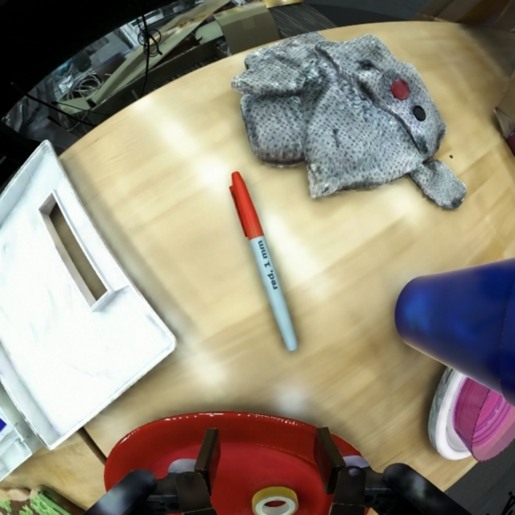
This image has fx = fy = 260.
* **the point at [349, 135] axial distance ahead of gripper:** 48 millimeters
* **Euclidean distance to the open white plastic box seen at [75, 336] from fingertips:** 182 millimeters
* **tool-frame planar TCP move to the grey animal hand puppet:** right 66 millimeters / up 225 millimeters
* **the yellow tape roll seen at [292, 506] horizontal side vs hand:** right
